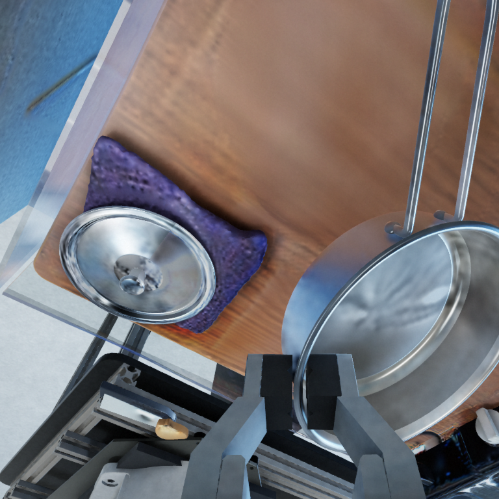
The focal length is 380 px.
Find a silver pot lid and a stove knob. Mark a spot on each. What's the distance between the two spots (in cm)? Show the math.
Silver pot lid: at (157, 287), depth ~ 24.9 cm
Stove knob: at (490, 431), depth ~ 32.7 cm
Offset across the image ~ 29.3 cm
Depth offset = 32.7 - 24.9 = 7.8 cm
Straight-line distance = sqrt(offset across the image**2 + depth offset**2) = sqrt(29.3**2 + 7.8**2) = 30.3 cm
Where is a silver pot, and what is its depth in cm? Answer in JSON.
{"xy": [419, 272], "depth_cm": 15.8}
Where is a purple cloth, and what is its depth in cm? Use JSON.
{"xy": [135, 182], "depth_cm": 21.1}
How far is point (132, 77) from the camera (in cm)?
19.0
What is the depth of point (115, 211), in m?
0.215
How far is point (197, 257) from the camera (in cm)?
23.8
